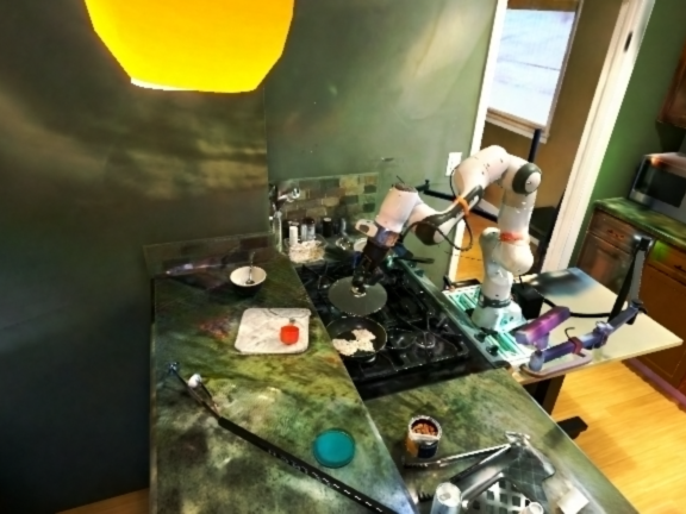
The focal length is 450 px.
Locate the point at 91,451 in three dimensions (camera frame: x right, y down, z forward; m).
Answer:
(-1.014, 0.784, 1.825)

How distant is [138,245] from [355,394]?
0.88 m

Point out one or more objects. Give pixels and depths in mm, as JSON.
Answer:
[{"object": "white cutting board", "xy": [251, 333], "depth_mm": 1296}, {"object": "glass pot lid", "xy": [336, 294], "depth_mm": 1438}]

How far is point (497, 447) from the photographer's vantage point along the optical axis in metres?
1.18

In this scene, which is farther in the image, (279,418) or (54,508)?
(54,508)

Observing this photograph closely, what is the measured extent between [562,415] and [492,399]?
143.2cm

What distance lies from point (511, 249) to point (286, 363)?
2.982 ft

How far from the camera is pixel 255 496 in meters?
0.89

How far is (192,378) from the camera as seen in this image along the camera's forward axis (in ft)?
3.63

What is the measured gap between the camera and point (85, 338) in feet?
5.18

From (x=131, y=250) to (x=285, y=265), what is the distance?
51.3 cm

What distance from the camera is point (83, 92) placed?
1232 millimetres

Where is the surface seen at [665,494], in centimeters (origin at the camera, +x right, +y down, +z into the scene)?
(150.8, 111.1, 209.0)

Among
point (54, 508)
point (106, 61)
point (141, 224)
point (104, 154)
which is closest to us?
point (106, 61)

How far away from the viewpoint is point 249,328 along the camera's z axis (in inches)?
51.71

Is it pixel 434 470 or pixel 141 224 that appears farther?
pixel 141 224

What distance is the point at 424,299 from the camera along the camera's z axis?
5.750 ft

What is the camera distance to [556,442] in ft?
4.03
